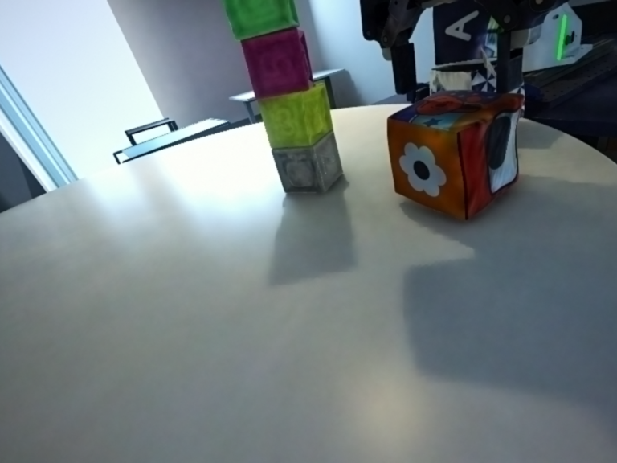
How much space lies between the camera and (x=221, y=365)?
0.665 feet

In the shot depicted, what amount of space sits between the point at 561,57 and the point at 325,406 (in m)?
0.79

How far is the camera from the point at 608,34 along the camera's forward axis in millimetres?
927

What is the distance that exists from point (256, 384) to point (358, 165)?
30.3 cm

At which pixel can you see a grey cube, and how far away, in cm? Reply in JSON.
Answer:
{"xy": [298, 172], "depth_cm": 37.6}

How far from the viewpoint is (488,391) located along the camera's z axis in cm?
14.2

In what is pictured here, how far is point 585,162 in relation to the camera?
28.1 cm

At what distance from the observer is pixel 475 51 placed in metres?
0.34

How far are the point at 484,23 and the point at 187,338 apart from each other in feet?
1.32

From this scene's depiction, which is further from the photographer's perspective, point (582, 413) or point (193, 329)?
point (193, 329)

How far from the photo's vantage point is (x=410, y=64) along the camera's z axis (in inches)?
10.98

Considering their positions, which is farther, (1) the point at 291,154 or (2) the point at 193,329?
(1) the point at 291,154

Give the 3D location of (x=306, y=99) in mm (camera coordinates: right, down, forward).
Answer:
(-1, -135, 341)

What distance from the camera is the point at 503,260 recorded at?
0.680ft

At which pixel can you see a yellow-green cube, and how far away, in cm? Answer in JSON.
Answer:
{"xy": [310, 120], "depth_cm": 35.0}

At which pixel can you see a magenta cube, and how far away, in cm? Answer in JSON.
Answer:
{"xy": [269, 67], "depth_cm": 32.7}

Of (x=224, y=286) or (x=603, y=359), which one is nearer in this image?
(x=603, y=359)

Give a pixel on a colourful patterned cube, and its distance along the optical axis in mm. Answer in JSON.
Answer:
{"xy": [429, 147], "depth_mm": 240}

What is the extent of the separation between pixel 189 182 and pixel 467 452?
507mm

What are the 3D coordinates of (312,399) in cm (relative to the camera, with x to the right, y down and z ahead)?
(0.3, 8.4, 16.6)

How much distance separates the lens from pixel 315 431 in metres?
0.15
